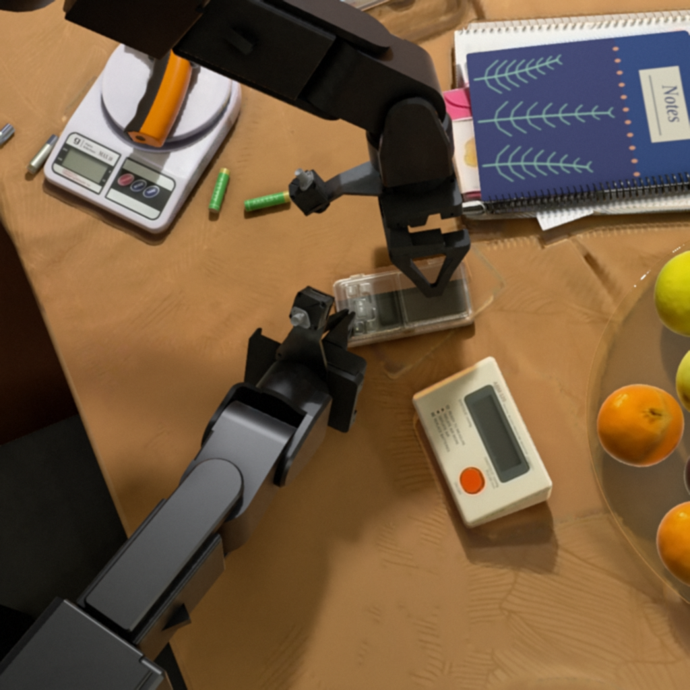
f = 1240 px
1. Along the viewing direction, how far away is the cream digital monitor at (x=467, y=402) (millimeters)?
~1059 mm
2. is the green battery at (x=272, y=201) nearer to camera compared to the orange at (x=641, y=436)
Reply YES or NO.
NO
3. Please determine whether the point at (x=662, y=193) is closer to the camera than the point at (x=41, y=667). Reply YES or NO.
NO
4. Need depth of the blue spiral notebook at (x=526, y=107) from the camera. Measure in millimeters.
~1147 mm
5. How far off is the point at (x=273, y=510) from whoever took this picture (millimeters)?
~1085 mm
